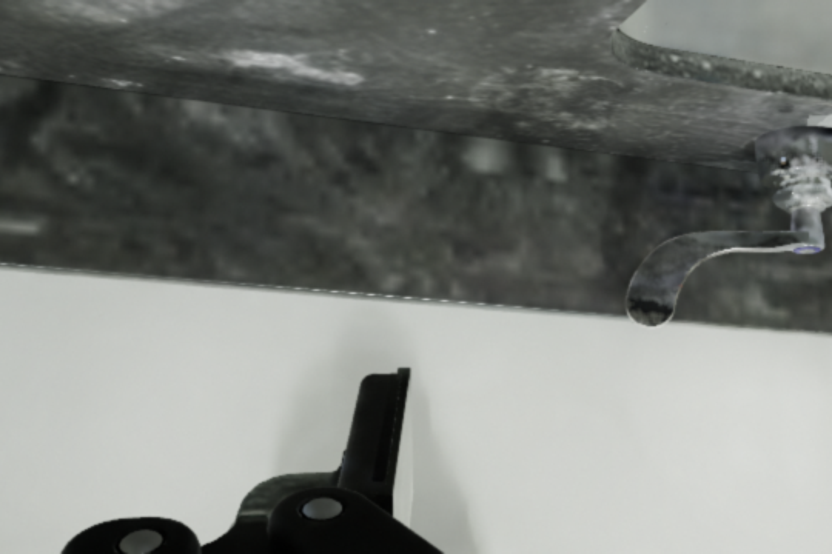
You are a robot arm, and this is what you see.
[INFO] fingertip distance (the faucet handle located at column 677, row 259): 42.3 centimetres
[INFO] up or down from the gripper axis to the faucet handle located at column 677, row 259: down
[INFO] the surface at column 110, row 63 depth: 50.7 centimetres
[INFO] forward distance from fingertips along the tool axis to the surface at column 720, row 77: 36.2 centimetres
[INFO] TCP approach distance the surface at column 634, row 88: 36.8 centimetres
